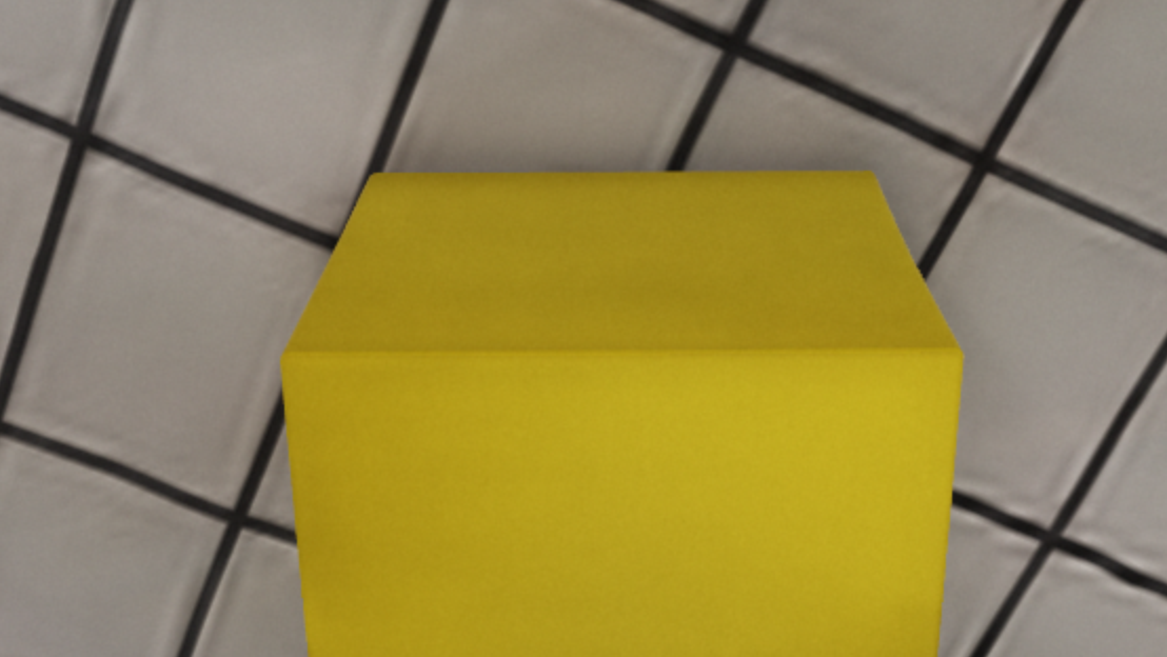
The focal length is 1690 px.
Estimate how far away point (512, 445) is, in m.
0.178
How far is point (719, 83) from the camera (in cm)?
23.1
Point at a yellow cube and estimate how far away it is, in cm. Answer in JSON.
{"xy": [502, 377], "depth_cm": 17.4}
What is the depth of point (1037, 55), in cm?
22.9
